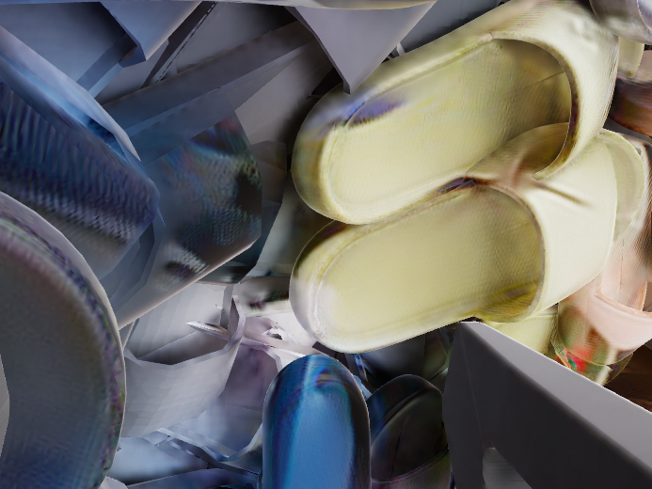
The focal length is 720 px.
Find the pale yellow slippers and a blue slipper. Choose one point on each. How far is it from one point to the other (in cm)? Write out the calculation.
Pale yellow slippers: pixel (442, 134), depth ≈ 39.7 cm
Blue slipper: pixel (318, 433), depth ≈ 41.9 cm
Gap in the image plane ≈ 18.4 cm
Depth gap = 41.9 − 39.7 = 2.2 cm
Distance = √(gap in the image plane² + depth gap²) = √(18.4² + 2.2²) = 18.5 cm
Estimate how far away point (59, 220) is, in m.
0.209
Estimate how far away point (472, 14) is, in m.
0.409
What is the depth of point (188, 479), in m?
0.528
